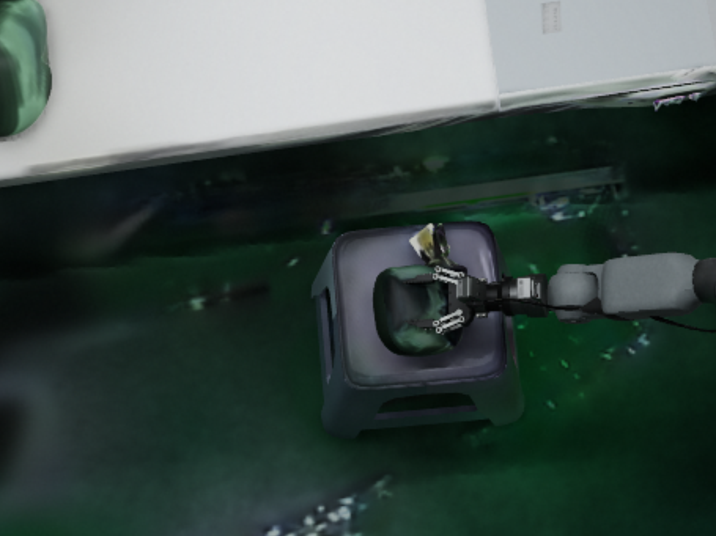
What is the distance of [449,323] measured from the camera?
3.565 metres

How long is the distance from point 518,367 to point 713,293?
793 mm

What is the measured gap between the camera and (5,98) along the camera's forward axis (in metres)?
3.497

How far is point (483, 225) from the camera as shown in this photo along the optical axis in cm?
375.1

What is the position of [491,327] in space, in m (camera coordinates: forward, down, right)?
(3.703, 0.106, 0.237)

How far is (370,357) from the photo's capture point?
3.697m

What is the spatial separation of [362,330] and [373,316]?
0.032 m

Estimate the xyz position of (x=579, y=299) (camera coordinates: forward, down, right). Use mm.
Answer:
(3494, 53, 370)

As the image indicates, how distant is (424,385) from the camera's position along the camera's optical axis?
146.11 inches

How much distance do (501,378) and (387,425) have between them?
1.177ft

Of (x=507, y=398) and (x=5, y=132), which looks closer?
(x=5, y=132)

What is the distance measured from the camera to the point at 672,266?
11.111 feet

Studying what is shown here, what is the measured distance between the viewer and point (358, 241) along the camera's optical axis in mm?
3742

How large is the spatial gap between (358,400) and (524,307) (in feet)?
1.372

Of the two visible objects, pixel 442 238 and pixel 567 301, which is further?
pixel 442 238

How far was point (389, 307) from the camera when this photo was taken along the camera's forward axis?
3612 mm
